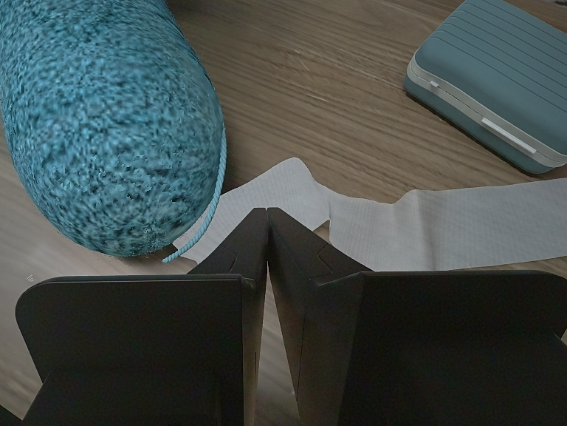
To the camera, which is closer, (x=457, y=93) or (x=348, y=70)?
(x=457, y=93)

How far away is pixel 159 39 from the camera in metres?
0.156

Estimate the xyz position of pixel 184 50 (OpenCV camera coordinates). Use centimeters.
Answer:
(-5.0, -8.1, 16.9)

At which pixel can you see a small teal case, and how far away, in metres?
[475, 58], 0.230 metres

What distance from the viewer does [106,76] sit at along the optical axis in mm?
135

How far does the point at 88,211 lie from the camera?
142 millimetres

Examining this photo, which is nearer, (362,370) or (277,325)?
(362,370)

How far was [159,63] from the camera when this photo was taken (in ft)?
0.488

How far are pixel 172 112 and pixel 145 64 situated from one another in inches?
0.91

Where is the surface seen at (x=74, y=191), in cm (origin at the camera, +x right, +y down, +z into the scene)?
(-8.8, -0.9, 13.7)

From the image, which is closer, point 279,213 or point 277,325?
point 279,213

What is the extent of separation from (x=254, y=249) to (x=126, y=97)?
0.098 metres

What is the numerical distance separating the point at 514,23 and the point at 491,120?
6.8 cm

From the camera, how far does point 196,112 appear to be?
0.516 ft

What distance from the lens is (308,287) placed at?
67mm

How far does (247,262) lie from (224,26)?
268 millimetres

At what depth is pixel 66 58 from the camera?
13.4 cm

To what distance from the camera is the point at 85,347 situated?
4.4 centimetres
